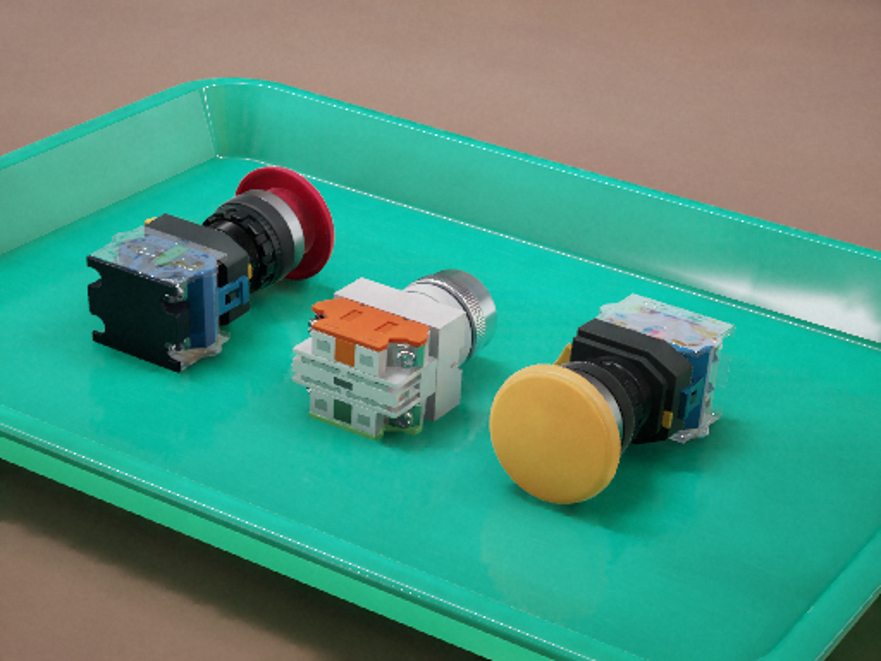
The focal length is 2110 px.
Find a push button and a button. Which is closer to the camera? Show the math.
Push button: at (219, 265), depth ≈ 62.6 cm
Button: at (556, 448), depth ≈ 55.3 cm
Comparison: 55.3 < 62.6
Answer: button
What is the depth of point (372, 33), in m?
0.920
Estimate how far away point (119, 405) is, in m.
0.599
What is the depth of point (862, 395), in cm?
63.0
